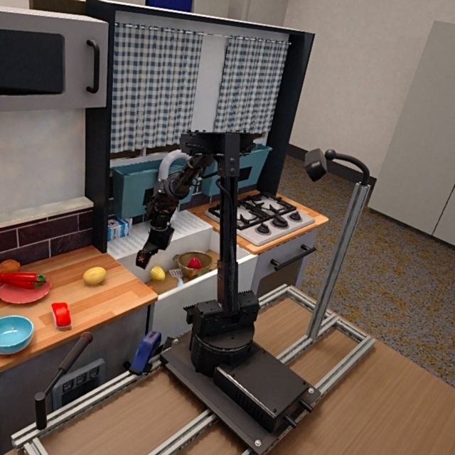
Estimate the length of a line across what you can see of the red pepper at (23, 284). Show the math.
Real size ≈ 7.2 cm
Edge pixels: (2, 283), (41, 286)
Apparent size = √((41 − 2)² + (286 − 283)²) = 39 px
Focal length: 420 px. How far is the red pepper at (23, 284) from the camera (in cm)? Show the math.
Depth = focal length × real size ÷ apparent size = 420 × 7.2 ÷ 39 = 77.5 cm
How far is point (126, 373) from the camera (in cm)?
66.1
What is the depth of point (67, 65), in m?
0.73
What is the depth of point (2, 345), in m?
0.66
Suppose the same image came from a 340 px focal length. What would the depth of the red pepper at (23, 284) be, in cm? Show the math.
Depth = focal length × real size ÷ apparent size = 340 × 7.2 ÷ 39 = 62.8 cm
